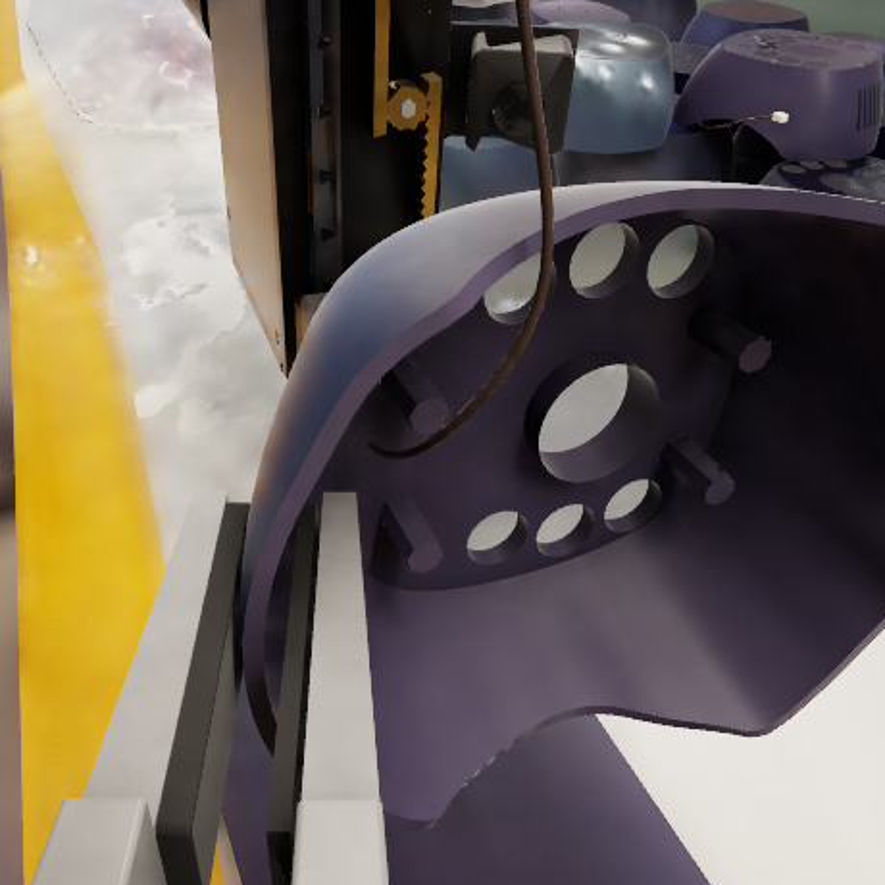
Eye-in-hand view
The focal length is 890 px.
The forward distance from the fingertips along the gripper's pointing direction to the dark purple rounded housing at (774, 87) is 14.7 inches.
